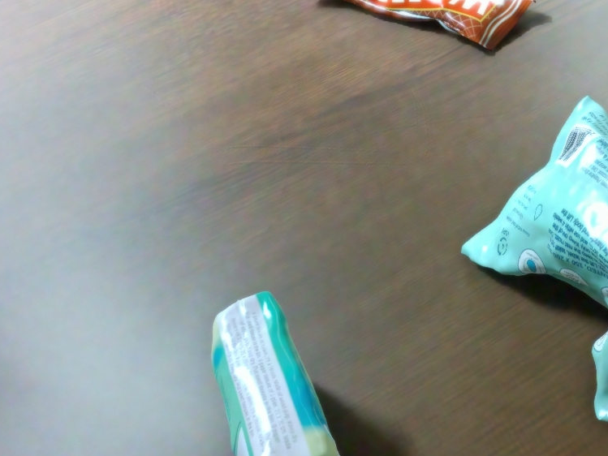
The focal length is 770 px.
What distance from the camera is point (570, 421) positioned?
25.8 centimetres

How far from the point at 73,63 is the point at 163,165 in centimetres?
17.2

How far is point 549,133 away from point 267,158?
0.146 meters

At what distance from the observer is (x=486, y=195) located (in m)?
0.348

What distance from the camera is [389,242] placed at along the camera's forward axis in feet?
1.126

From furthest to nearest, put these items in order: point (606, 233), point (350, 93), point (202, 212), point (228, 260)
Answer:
point (350, 93), point (202, 212), point (228, 260), point (606, 233)

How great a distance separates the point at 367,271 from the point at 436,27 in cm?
20.0

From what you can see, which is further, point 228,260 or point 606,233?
point 228,260

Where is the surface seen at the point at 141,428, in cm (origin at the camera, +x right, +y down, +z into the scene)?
(-6.4, 7.9, 30.5)

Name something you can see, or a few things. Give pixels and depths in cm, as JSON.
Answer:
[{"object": "mint green packet", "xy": [567, 230], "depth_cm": 26.0}]

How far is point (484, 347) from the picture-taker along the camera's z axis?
28.9 centimetres

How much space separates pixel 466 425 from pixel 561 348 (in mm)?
47

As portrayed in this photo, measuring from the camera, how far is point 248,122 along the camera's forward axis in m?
0.444

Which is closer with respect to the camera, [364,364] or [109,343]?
[364,364]

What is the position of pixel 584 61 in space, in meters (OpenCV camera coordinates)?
(0.148, -0.088, 0.402)

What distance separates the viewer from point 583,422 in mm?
257

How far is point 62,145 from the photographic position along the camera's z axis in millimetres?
479

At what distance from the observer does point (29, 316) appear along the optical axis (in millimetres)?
372
